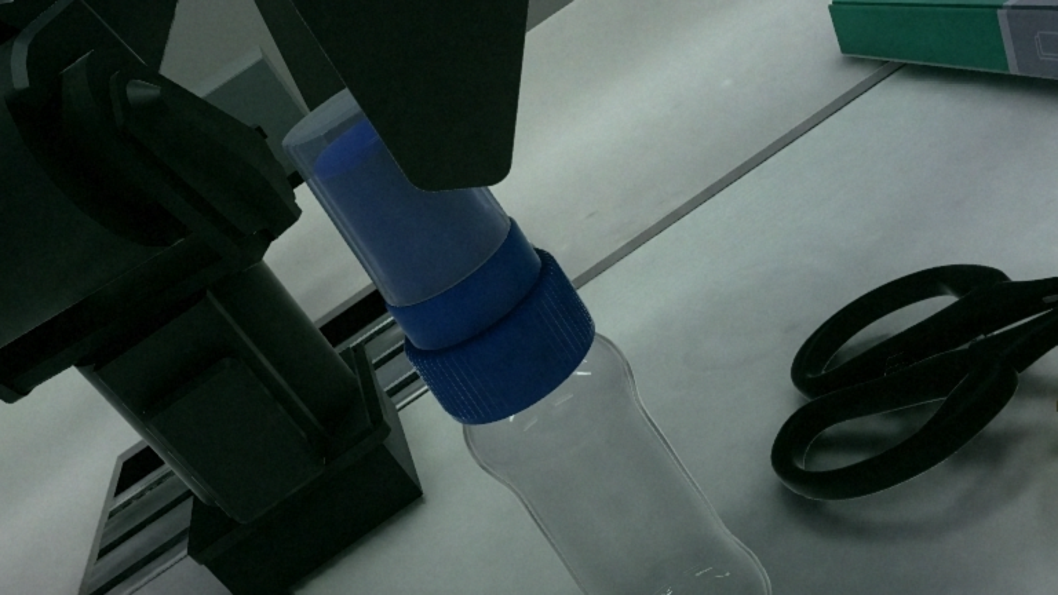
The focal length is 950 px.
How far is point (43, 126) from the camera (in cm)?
20.4
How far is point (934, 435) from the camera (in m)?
0.168
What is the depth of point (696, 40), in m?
0.480
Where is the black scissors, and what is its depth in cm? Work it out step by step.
Position in the image: (832, 400)
Edge pixels: (772, 470), (1041, 278)
Size in the image = sqrt((1041 - 772)^2 + (470 - 278)^2) = 330 px
Real size: about 6.3 cm
Distance = focal length * real size / size in the image = 950 * 6.3 / 330 = 18.1 cm
